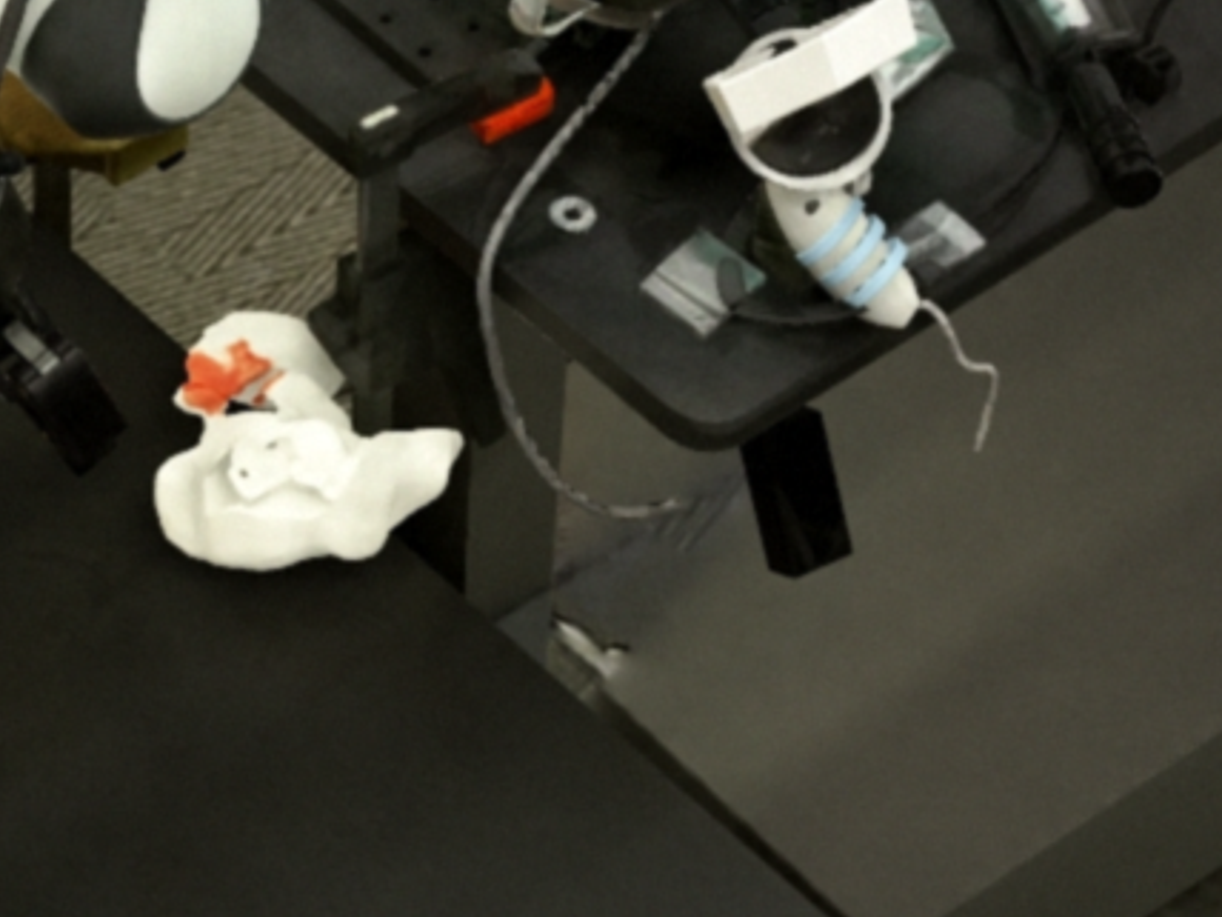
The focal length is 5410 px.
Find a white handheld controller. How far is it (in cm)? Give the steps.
Location: (809, 149)
Endpoints: (800, 29), (908, 319)
Span in pixels = sqrt((908 - 800)^2 + (319 - 29)^2) = 309 px
Actual span: about 12.7 cm
Depth = focal length * actual span / span in pixels = 5410 * 12.7 / 309 = 222.4 cm
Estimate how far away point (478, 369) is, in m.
2.37
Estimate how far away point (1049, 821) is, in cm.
283.6
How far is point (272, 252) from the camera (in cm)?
346.1
